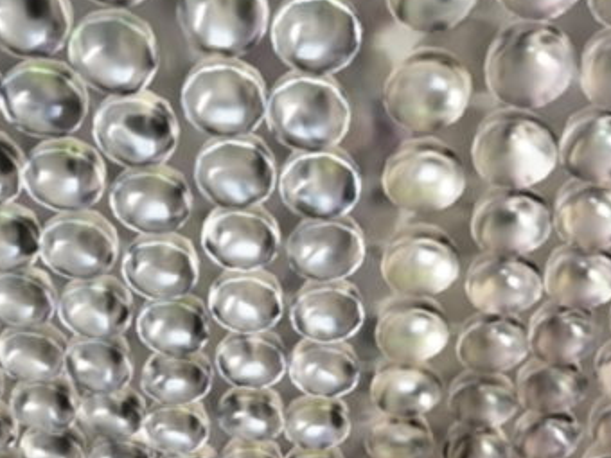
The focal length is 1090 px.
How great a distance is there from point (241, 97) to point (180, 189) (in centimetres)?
1.1

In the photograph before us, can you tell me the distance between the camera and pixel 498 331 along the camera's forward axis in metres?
0.101

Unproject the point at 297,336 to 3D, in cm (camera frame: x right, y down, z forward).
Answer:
(-0.1, 1.0, 10.4)

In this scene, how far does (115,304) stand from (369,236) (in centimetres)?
2.3

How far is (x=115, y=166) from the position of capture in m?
0.093

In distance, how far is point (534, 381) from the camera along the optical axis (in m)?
0.104

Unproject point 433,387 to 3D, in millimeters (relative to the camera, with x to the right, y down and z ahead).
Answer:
(12, 15, 103)

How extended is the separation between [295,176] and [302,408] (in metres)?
0.027

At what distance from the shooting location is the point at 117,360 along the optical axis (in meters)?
0.100

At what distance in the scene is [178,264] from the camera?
0.093m

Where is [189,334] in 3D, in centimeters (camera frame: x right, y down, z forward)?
(-1.0, 0.9, 9.7)

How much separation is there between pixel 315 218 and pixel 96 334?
2.4 cm

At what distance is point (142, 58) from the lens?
3.19 inches

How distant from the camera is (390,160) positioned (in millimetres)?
87

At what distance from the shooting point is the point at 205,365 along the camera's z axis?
10.2 centimetres

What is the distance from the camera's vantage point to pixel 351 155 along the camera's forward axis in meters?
0.091

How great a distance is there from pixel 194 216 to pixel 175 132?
0.040ft
